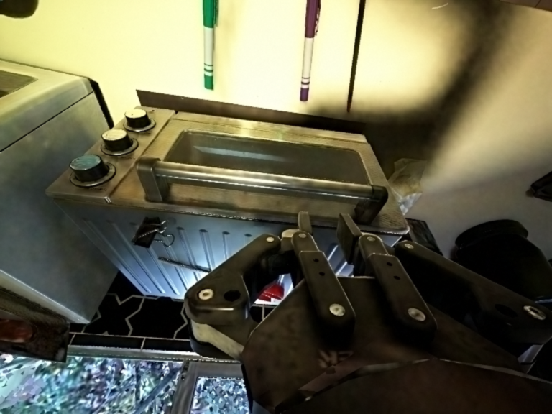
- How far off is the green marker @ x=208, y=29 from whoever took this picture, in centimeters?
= 31
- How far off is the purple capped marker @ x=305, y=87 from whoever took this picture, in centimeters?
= 36
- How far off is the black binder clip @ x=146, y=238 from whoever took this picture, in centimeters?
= 23
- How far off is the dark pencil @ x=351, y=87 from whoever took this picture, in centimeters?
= 37
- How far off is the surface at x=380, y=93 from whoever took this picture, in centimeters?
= 38
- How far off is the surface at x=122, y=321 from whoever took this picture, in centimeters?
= 54
